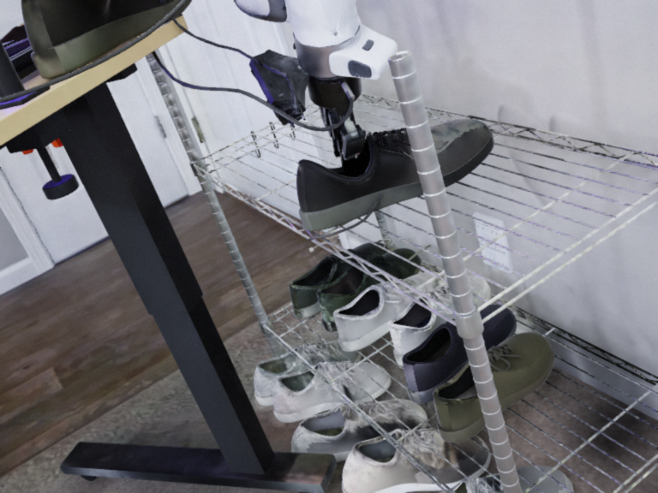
In the comparison between the black shoe at pixel (346, 192) and the point at (267, 470), the closer to the camera is the black shoe at pixel (346, 192).
In this image, the depth of the wire shelf rack at pixel (465, 329) is roughly eighty-one centimetres.
Seen from the camera, the point at (110, 436) lies at a depth of one hundred seventy-nine centimetres.
Looking at the point at (128, 179) and the point at (313, 470), the one further back is the point at (313, 470).
The wire shelf rack at pixel (465, 329) lies at a distance from the black shoe at pixel (346, 192) of about thirty-three centimetres.
The distance separating the point at (128, 179) and the point at (543, 320) is roughly eighty-four centimetres.
The point at (543, 320) lies at roughly one hundred forty-four centimetres from the camera.
Out of the point at (130, 484) and the point at (441, 241), the one further from the camera is the point at (130, 484).
